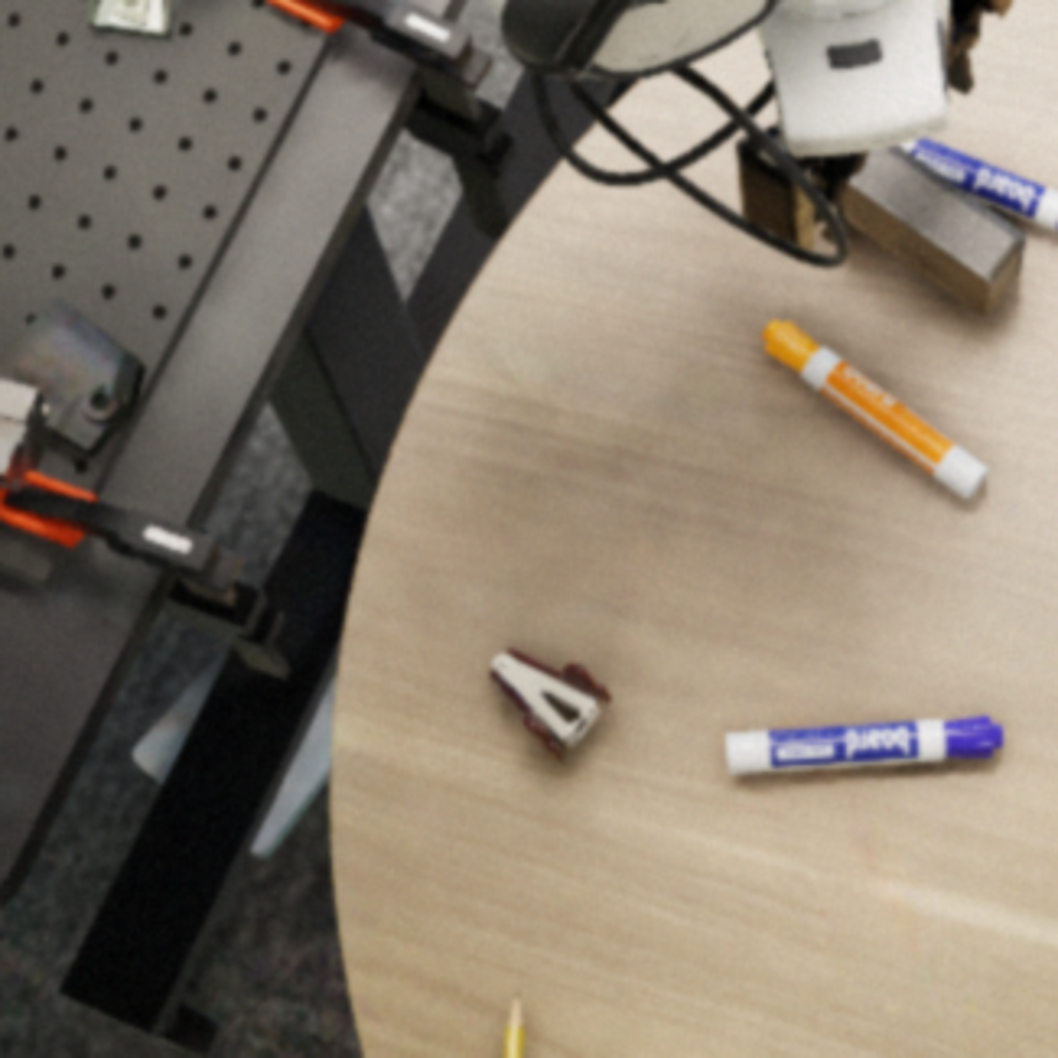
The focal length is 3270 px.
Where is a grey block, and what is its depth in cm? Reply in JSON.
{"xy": [952, 239], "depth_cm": 147.5}
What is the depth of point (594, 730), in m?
1.442
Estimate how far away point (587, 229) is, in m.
1.533
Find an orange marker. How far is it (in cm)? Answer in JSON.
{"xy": [939, 447], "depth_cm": 147.2}
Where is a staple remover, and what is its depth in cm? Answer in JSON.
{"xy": [529, 688], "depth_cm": 143.1}
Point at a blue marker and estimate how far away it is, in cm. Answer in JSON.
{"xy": [808, 753], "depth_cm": 142.1}
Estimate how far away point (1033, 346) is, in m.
1.509
